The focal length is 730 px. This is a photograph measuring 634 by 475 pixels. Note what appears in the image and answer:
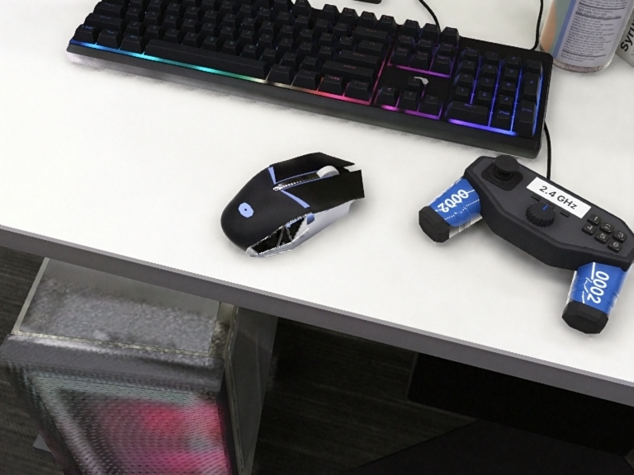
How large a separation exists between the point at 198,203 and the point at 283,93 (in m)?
0.137

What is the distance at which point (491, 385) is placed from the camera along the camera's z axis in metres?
1.156

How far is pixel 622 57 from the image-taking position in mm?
721

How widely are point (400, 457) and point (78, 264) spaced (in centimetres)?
79.6

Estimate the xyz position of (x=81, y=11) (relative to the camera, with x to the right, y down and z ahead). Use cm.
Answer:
(-24.1, -23.1, 74.3)

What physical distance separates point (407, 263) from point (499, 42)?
1.009ft

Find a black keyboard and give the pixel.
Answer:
(295,48)

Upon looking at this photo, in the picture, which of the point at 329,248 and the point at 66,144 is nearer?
the point at 329,248

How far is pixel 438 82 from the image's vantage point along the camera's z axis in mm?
658

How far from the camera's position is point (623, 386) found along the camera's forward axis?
49.5cm

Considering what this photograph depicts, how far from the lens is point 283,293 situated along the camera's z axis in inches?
20.78

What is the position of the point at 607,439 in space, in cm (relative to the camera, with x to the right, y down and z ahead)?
(47.3, 32.8, 118.2)

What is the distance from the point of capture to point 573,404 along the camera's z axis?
1.133m

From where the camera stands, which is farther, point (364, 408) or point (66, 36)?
point (364, 408)

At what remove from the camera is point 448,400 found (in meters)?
1.227

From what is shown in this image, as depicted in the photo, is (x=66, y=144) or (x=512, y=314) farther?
(x=66, y=144)

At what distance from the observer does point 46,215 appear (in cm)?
56.7

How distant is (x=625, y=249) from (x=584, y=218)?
1.44 inches
